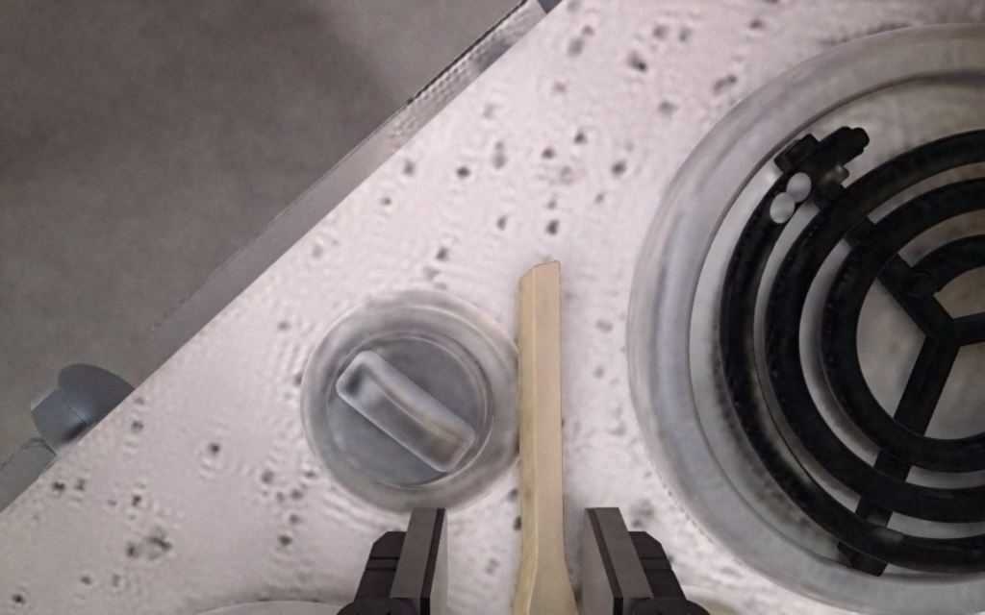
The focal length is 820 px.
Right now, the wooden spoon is 25 millimeters from the gripper tips.
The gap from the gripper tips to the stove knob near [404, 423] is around 37 millimeters.
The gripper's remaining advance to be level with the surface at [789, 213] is 18 millimeters.
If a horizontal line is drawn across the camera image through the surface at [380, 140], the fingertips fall below it.
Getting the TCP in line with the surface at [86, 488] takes 103 millimeters left and 2 millimeters up.
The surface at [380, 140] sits 317 millimeters from the camera.
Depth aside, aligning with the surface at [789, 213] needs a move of 57 millimeters right and 69 millimeters up.
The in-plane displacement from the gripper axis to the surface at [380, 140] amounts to 48 millimeters left and 84 millimeters up.
